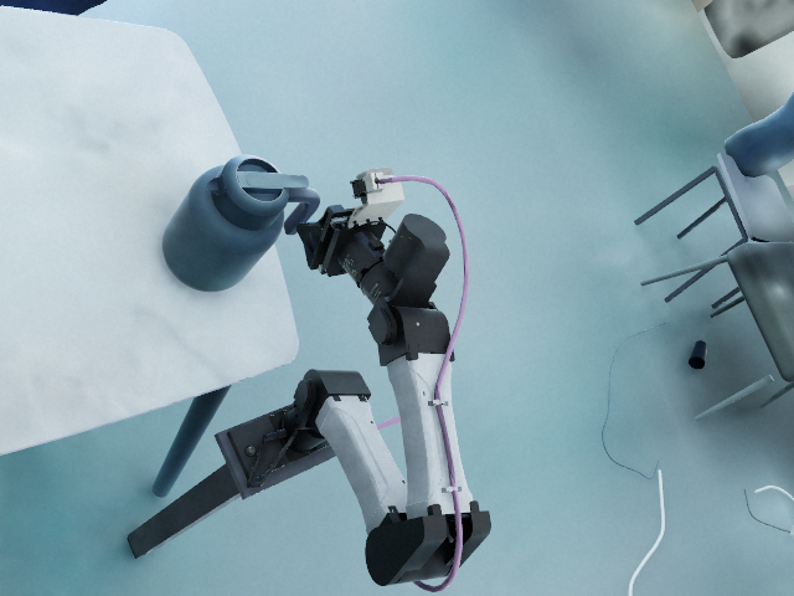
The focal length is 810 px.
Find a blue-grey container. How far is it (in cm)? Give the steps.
Pixel: (237, 231)
Endpoints: (197, 177), (264, 255)
Apparent size = sqrt((264 - 197)**2 + (255 - 177)**2) = 103 px
True size ~ 13.9 cm
Distance from the camera = focal length * true size / apparent size = 810 * 13.9 / 103 = 109.3 cm
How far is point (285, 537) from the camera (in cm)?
192.2
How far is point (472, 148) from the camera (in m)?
2.958
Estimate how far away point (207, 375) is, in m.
1.163
